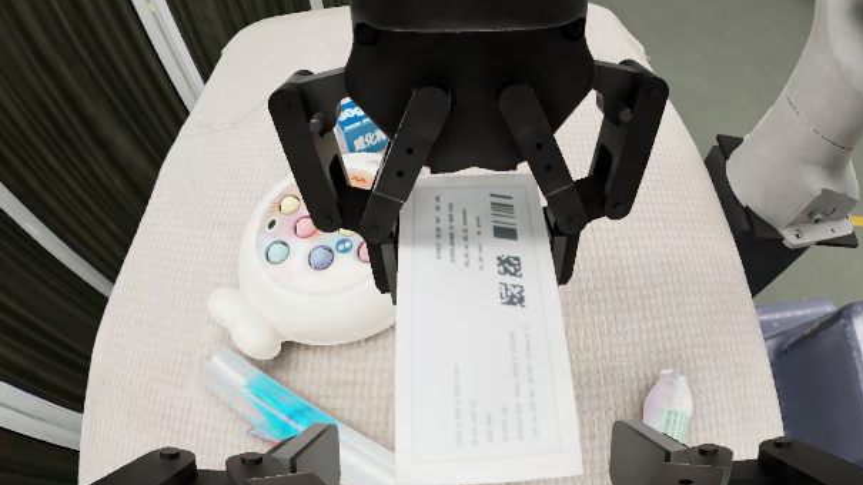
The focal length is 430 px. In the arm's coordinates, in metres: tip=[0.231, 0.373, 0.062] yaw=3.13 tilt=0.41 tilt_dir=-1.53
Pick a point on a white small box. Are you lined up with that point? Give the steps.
White small box: pixel (455, 294)
Where the gripper would land: (476, 453)
Error right in the picture ≈ -0.007 m
Error up in the picture ≈ 0.058 m
Picture right, in the arm's axes = (cos(yaw), sin(yaw)) = (cos(3.13), sin(3.13)) = (-1.000, 0.012)
Picture up, in the arm's axes = (-sin(yaw), cos(yaw)) = (-0.012, -1.000)
Move = error right × picture right + error up × picture up = -0.007 × (-1.000, 0.012) + 0.058 × (-0.012, -1.000) = (0.006, -0.058) m
New position = tip + move = (0.231, 0.373) + (0.006, -0.058) = (0.237, 0.315) m
Length of the move = √(0.006² + (-0.058)²) = 0.058 m
Lined up (within 0.02 m)? 0.058 ≥ 0.02, so no
